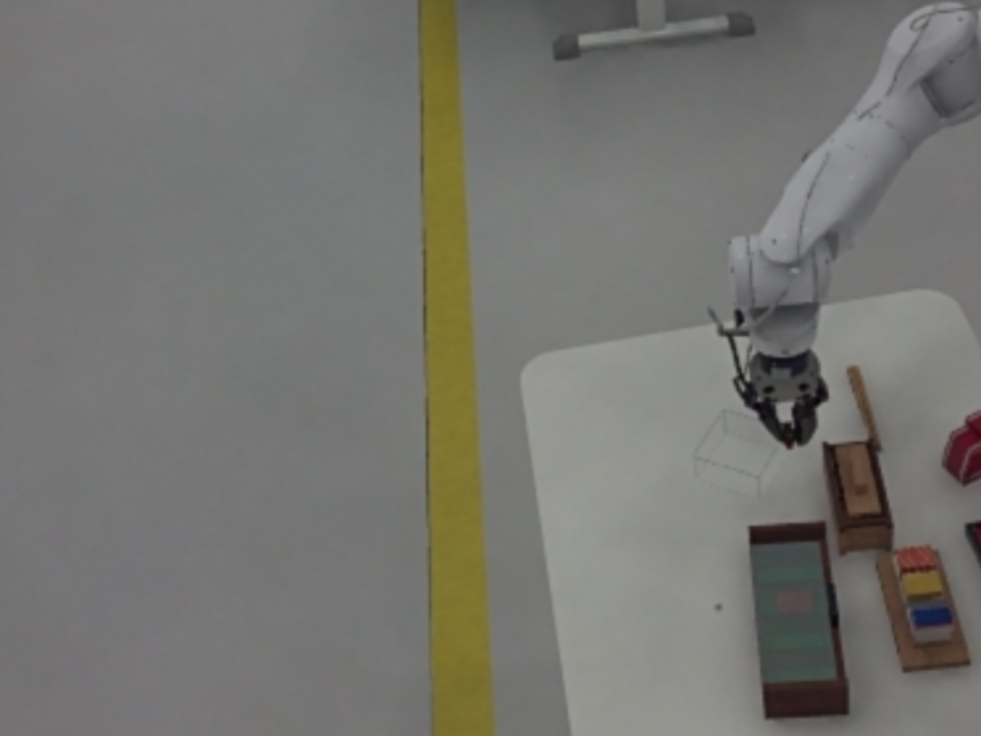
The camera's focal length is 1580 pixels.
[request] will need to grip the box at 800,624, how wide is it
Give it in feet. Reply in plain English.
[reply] The physical width of the box at 800,624 comes out to 0.3 ft.
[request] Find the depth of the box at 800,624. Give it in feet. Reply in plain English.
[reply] The box at 800,624 is at a depth of 5.6 ft.
